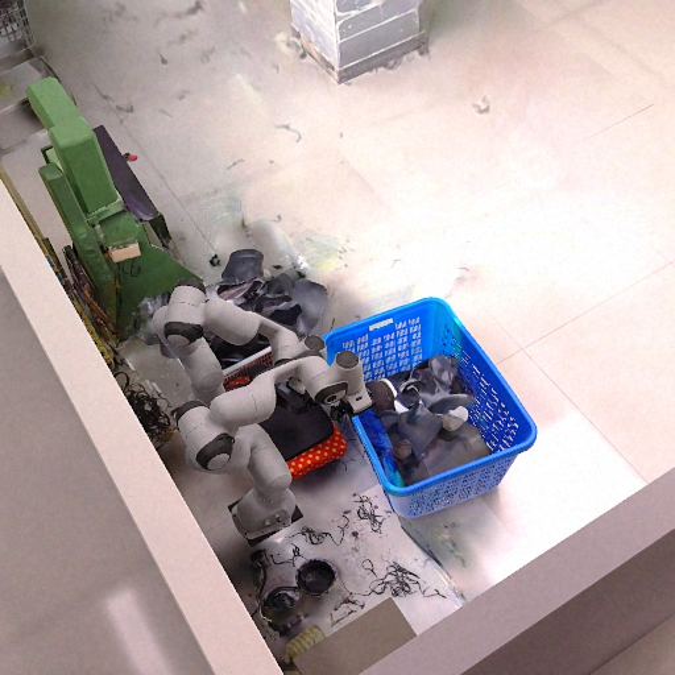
Query: I'd like the distance from the camera to the round open container at column 318, row 576.
Result: about 3.18 meters
Query: Quick one: depth of the blue plastic basket at column 440, row 319?
Result: about 3.44 meters
Query: What's the depth to the point at column 106, row 265?
Result: about 3.47 meters
Query: Please give distance of the round open container at column 318, row 576 from the point at column 178, row 422.
Result: about 0.91 meters
Query: How far do you reckon the point at column 174, row 524 is from the point at column 96, row 376?
Result: about 0.50 meters
Query: Check whether the distance from the camera to the point at column 178, row 422 is below 1 meter.
Result: no
Query: Tell me: the point at column 96, row 376 or the point at column 379, row 386, which is nearer the camera?
Result: the point at column 96, row 376
